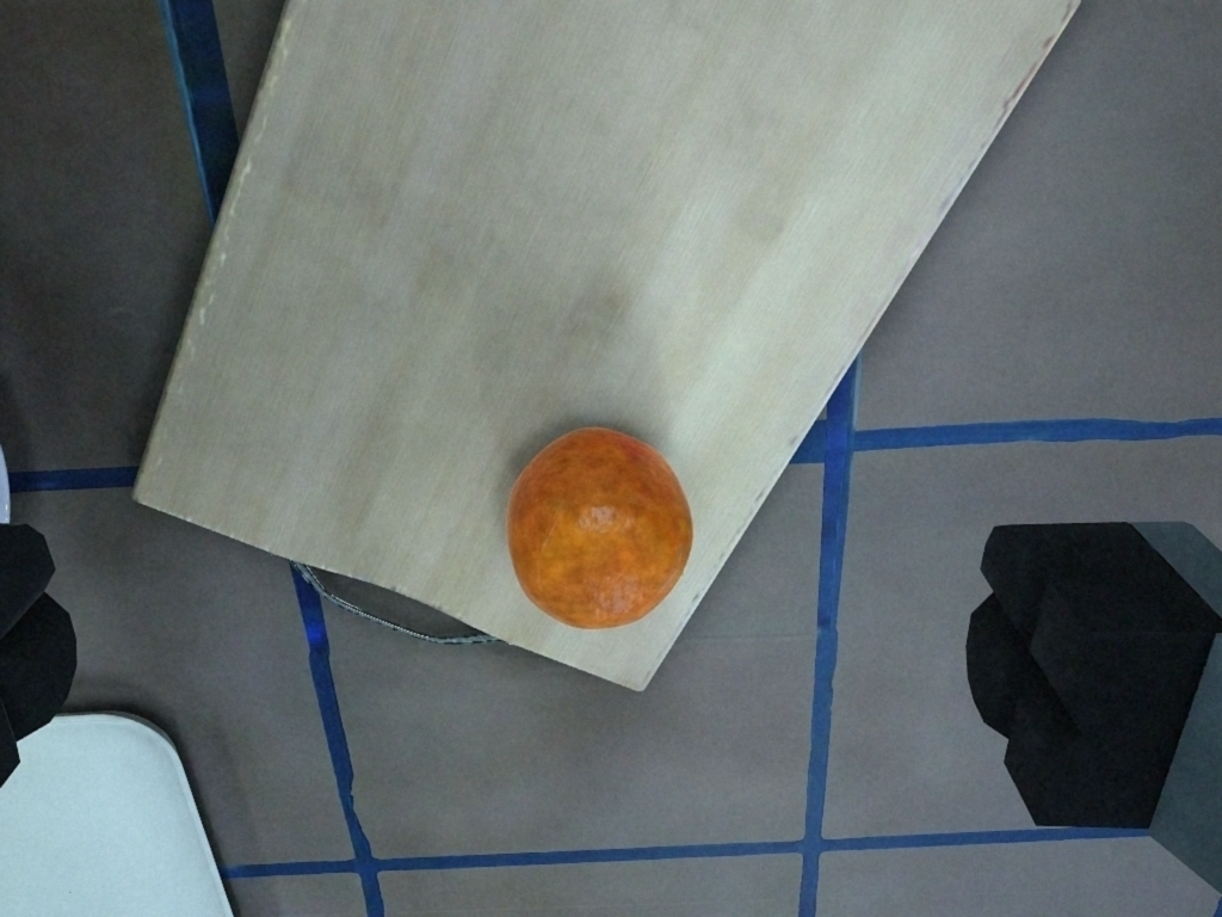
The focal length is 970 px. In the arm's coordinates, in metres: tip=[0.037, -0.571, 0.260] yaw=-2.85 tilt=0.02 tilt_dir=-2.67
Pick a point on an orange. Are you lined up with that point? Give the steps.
Orange: at (597, 508)
Spot straight below the gripper: (572, 126)
Gap right in the picture ≈ 0.008 m
Gap up in the picture ≈ -0.118 m
Picture right, in the arm's axes = (cos(yaw), sin(yaw)) = (cos(-2.85), sin(-2.85)) = (-0.958, -0.287)
Picture up, in the arm's axes = (-sin(yaw), cos(yaw)) = (0.287, -0.958)
Move = gap right × picture right + gap up × picture up = 0.008 × (-0.958, -0.287) + (-0.118) × (0.287, -0.958) = (-0.042, 0.111) m
Target = tip + move = (0.037, -0.571) + (-0.042, 0.111) = (-0.005, -0.460) m
Distance to move = √((-0.042)² + 0.111²) = 0.119 m
Lined up (within 0.02 m)? 0.119 ≥ 0.02, so no
